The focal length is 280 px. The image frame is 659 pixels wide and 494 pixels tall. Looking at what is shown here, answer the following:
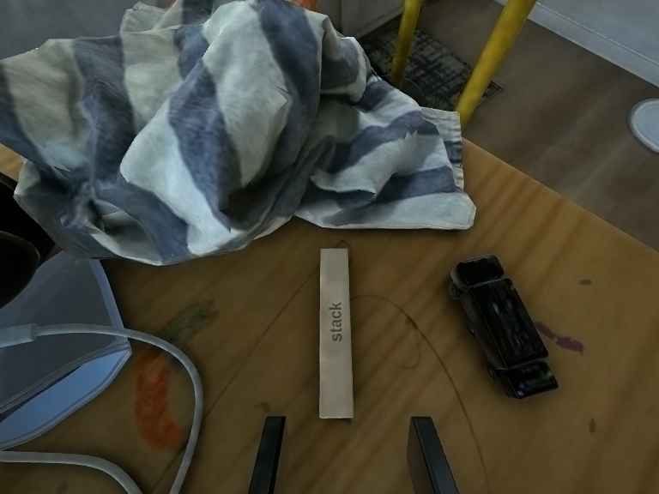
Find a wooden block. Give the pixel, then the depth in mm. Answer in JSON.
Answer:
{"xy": [334, 280], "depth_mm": 139}

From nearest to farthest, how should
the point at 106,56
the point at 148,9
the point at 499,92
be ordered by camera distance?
the point at 106,56, the point at 148,9, the point at 499,92

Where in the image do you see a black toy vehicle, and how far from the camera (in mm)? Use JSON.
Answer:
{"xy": [513, 359], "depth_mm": 131}

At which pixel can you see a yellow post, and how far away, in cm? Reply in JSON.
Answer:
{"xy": [514, 9], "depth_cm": 71.6}

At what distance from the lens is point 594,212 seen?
1.254 m

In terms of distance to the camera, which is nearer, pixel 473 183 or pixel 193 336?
pixel 193 336

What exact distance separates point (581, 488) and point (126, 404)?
21.5 cm

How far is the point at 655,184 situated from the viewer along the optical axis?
1.309 meters

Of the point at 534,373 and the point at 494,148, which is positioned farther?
the point at 494,148

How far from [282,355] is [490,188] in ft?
0.549

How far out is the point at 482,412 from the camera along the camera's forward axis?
138 millimetres

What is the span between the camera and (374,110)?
204 mm

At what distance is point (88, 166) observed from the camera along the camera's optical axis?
122mm

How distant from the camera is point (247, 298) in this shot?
0.528 ft

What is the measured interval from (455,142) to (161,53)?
189 millimetres

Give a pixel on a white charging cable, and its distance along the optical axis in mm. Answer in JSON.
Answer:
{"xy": [12, 332], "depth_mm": 119}

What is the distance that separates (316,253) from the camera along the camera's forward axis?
0.171 m

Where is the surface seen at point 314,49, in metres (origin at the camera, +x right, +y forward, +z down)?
(-0.006, 0.121, -0.084)

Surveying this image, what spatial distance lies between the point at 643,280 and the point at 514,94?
1811 millimetres

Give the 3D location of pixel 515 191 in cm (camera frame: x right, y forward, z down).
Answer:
(12.3, 18.8, -3.7)

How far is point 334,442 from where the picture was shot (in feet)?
0.439
